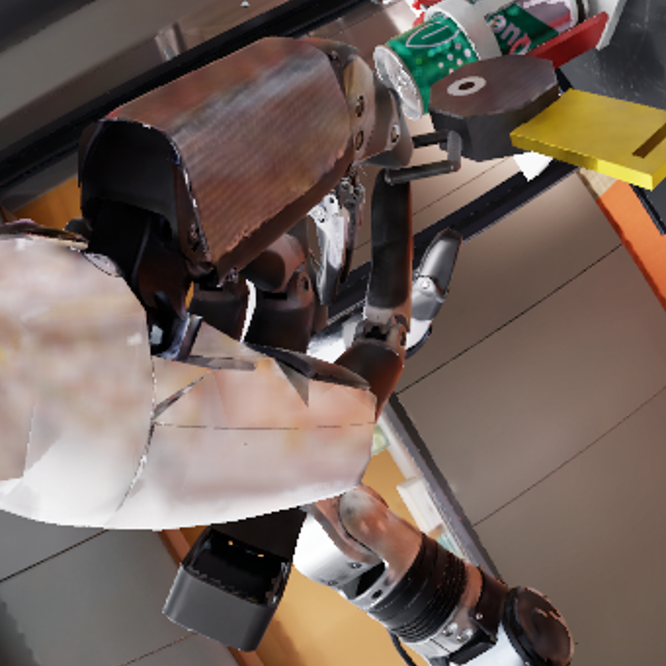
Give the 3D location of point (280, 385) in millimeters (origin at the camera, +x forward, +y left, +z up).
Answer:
(105, 8, -8)

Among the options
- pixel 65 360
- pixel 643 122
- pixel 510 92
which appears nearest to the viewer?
pixel 65 360

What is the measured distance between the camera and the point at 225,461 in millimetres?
92

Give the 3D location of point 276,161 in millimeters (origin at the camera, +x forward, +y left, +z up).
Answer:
(104, 8, 26)

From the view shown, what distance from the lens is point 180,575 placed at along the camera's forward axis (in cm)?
29.2

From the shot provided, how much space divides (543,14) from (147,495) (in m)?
0.410

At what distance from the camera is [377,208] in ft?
0.591

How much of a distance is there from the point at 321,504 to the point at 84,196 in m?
0.315

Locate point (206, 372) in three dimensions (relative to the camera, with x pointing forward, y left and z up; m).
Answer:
(0.087, 0.016, -0.005)

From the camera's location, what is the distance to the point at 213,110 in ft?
0.300

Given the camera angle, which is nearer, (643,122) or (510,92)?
(643,122)

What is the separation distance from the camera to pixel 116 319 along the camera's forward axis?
8.0 centimetres

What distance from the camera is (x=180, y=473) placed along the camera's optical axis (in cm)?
8.5

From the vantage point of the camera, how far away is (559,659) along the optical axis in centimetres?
38.6

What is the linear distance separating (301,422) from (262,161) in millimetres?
42

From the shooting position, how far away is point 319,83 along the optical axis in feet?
0.369

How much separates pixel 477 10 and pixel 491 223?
0.302 m

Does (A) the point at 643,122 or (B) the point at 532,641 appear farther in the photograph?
(B) the point at 532,641

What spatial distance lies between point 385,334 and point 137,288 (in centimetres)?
9.9

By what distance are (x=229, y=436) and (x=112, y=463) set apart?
0.059 ft

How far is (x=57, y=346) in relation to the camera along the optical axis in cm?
7.6

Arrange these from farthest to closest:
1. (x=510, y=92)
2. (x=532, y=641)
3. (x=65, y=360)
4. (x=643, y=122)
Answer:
(x=532, y=641) > (x=510, y=92) > (x=643, y=122) > (x=65, y=360)
